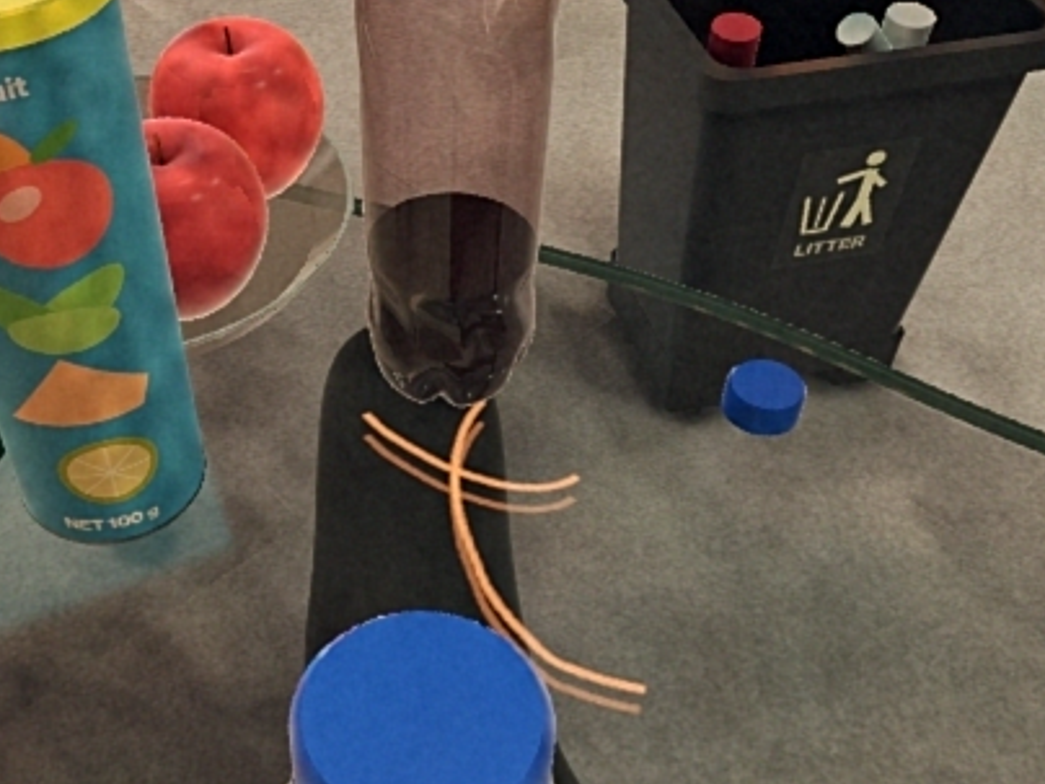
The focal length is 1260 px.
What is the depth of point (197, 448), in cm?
45.4
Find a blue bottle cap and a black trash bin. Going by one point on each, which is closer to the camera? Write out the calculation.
Blue bottle cap: at (769, 407), depth ≈ 46.9 cm
Black trash bin: at (841, 190), depth ≈ 86.7 cm
Comparison: 46.9 < 86.7
Closer: blue bottle cap
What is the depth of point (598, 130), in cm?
131.3
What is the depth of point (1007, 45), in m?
0.784
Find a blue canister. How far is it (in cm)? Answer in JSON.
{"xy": [60, 247], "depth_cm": 35.2}
